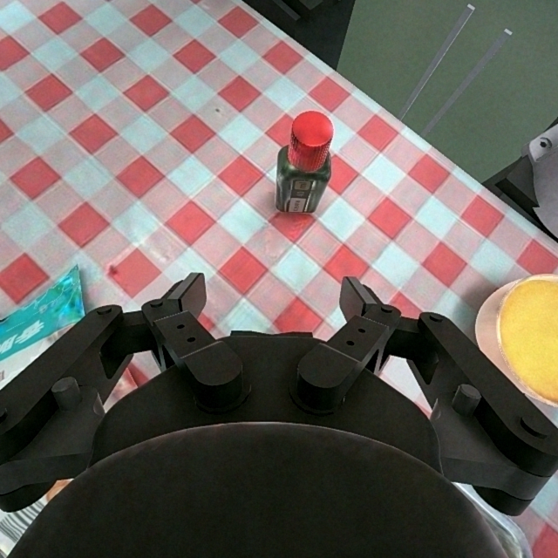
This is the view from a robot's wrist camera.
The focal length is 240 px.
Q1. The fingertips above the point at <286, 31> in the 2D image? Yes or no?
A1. no

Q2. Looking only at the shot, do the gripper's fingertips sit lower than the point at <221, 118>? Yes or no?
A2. yes

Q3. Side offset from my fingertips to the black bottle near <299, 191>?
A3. 2.3 centimetres right

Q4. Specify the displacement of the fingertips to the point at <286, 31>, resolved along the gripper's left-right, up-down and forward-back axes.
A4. 1.7 centimetres right, then 26.2 centimetres up, then 32.7 centimetres forward

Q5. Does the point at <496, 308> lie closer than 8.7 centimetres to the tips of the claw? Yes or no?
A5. no

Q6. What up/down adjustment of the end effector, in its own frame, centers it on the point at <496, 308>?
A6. 4.6 centimetres down

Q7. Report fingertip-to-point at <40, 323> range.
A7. 22.5 centimetres

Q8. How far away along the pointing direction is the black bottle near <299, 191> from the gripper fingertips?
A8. 9.6 centimetres

